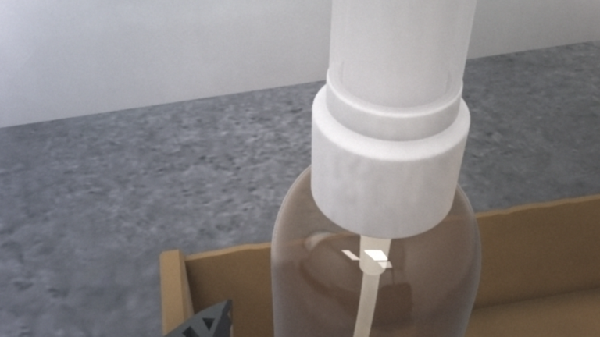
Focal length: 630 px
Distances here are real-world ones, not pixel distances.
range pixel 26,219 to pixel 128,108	7.4 cm
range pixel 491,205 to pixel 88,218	14.9 cm
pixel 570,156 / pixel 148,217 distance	17.0 cm
